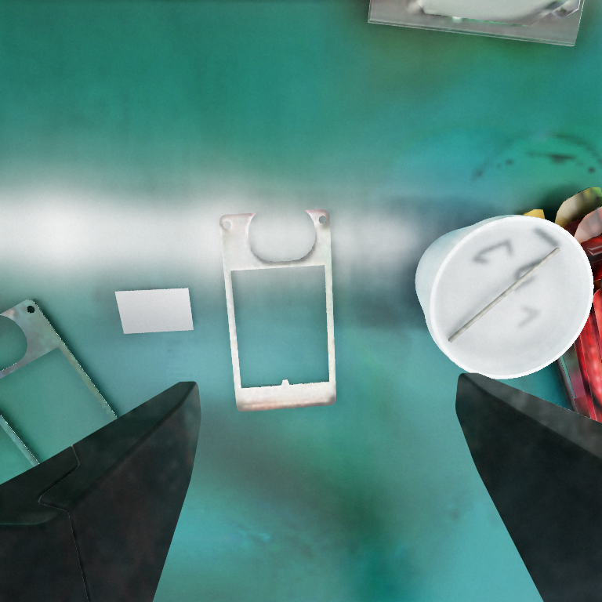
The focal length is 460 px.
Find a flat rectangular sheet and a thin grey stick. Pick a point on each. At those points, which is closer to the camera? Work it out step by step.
Flat rectangular sheet: pixel (154, 304), depth ≈ 21.2 cm
Thin grey stick: pixel (543, 262), depth ≈ 17.8 cm
Comparison: 17.8 < 21.2
Answer: thin grey stick
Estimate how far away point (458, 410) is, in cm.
10.6
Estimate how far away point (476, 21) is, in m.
0.19
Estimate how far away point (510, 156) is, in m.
0.21
